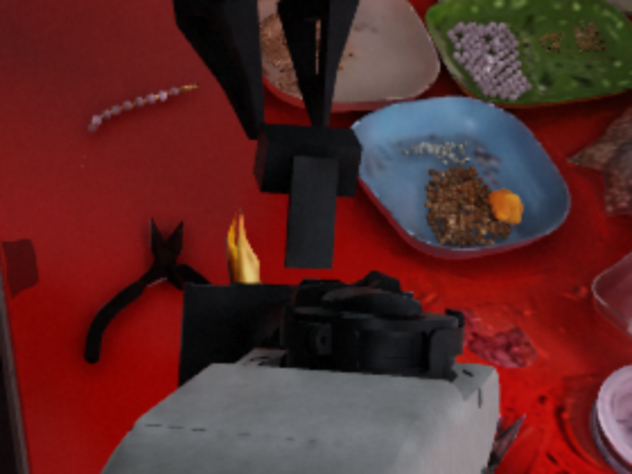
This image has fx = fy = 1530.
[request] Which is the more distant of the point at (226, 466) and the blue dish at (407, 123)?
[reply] the blue dish at (407, 123)
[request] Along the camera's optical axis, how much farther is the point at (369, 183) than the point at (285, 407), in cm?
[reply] ~51.8 cm
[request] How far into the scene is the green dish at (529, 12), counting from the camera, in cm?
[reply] ~115.3 cm
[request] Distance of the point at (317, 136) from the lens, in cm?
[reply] ~67.3 cm
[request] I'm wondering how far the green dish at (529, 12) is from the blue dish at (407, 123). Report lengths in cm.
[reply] ~18.7 cm
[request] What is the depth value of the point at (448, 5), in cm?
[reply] ~112.0 cm
